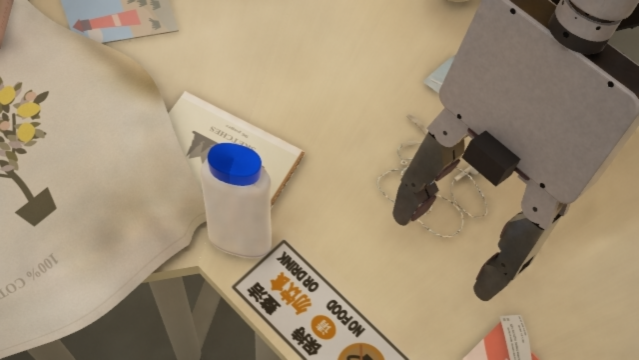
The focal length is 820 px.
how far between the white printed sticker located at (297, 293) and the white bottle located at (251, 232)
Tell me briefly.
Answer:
~4.1 inches
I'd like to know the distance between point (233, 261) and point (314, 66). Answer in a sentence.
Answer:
My estimate is 11.2 inches.
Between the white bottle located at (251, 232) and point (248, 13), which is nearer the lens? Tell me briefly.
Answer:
Closer: the white bottle located at (251, 232)
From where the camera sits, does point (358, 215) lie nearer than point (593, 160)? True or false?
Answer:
False
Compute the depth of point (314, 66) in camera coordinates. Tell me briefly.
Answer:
Somewhere near 41.8 inches.
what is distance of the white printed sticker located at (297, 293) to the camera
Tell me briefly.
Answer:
36.4 inches from the camera.
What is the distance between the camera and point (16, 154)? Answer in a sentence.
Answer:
I'd say 38.3 inches.
